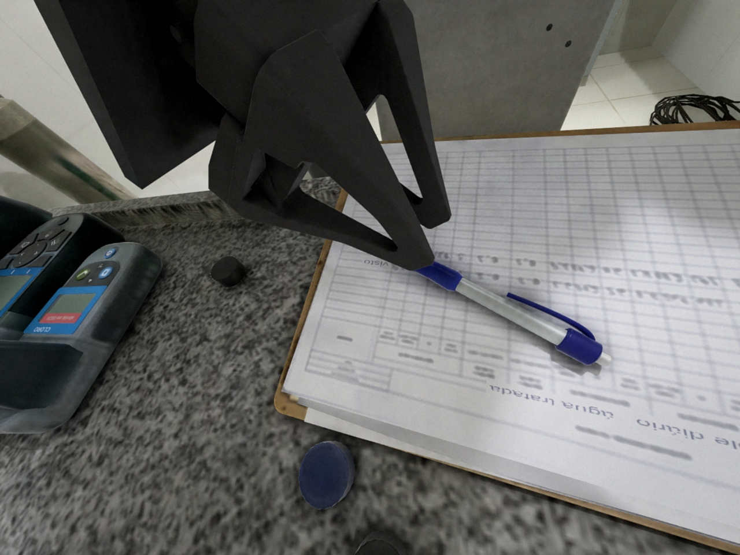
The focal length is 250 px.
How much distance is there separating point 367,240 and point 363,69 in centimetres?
6.0

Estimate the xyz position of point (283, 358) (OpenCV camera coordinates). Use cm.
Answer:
(-6.0, 5.6, 17.0)

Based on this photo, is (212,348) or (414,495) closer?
(414,495)

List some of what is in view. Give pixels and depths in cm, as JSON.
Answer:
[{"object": "grey handheld meter", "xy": [88, 323], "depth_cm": 18.5}, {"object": "blue cap", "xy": [322, 476], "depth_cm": 11.9}]

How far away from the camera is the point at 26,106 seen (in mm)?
506

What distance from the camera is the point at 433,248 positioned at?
0.537ft

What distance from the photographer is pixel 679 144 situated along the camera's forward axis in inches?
6.12

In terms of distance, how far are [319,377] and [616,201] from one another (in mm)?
208

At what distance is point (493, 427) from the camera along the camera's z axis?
117mm

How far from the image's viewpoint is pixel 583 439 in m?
0.109

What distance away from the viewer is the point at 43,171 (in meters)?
0.452

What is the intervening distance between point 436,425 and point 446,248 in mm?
102

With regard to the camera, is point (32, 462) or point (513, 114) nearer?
point (32, 462)

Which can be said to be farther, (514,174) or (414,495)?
(514,174)

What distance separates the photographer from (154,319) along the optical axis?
8.41 inches

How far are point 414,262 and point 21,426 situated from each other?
265 mm

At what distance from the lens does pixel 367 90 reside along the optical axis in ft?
0.301

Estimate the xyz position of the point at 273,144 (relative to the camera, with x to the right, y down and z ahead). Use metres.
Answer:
(-0.024, -0.033, 0.061)
